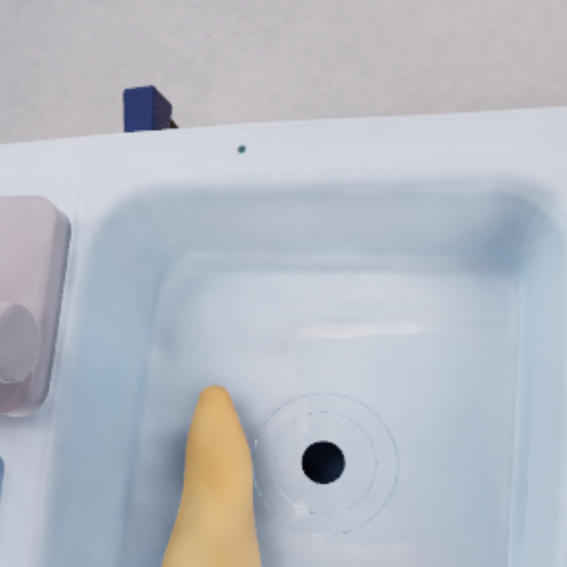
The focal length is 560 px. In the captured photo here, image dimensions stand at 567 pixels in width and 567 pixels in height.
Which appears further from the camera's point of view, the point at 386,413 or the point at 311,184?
the point at 386,413

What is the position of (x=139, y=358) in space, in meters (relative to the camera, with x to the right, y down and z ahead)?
(-0.068, 0.036, 0.253)

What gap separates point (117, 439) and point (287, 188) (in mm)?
129

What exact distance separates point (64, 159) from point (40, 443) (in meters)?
0.117

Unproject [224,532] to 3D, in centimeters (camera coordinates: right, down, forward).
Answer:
(-2.3, 9.5, 19.8)

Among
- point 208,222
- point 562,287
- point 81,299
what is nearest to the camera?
point 562,287

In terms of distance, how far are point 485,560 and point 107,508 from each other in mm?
156

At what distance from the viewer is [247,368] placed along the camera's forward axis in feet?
0.820

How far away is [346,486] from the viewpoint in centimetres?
23.0

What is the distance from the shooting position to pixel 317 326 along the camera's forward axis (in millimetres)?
251

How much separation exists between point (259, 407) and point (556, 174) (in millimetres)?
139

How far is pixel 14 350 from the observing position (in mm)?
164

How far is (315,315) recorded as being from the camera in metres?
0.252

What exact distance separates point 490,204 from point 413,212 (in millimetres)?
26

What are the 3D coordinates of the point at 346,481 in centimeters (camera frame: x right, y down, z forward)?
(2.6, 8.5, 23.1)

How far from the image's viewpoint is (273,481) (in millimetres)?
235

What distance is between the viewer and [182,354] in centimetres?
25.7

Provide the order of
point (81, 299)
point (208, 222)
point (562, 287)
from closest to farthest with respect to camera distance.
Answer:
point (562, 287)
point (81, 299)
point (208, 222)

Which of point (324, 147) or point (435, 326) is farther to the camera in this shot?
point (435, 326)

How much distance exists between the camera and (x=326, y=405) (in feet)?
0.791

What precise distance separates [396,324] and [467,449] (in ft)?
0.191

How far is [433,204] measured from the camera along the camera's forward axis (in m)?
0.215
